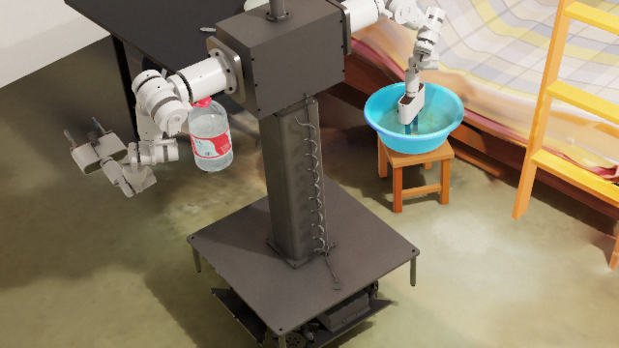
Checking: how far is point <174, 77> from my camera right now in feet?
7.7 feet
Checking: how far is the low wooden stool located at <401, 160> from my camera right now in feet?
11.0 feet
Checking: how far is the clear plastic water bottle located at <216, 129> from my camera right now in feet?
12.1 feet
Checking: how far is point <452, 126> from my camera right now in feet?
10.8 feet
